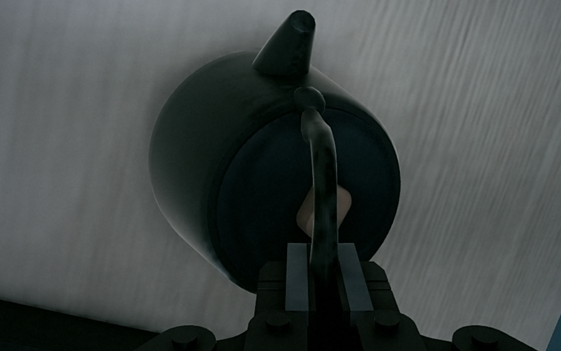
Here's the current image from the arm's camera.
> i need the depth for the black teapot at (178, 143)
0.228 m
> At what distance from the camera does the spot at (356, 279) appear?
0.144 m
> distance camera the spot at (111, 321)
0.295 m
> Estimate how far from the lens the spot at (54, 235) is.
0.272 m
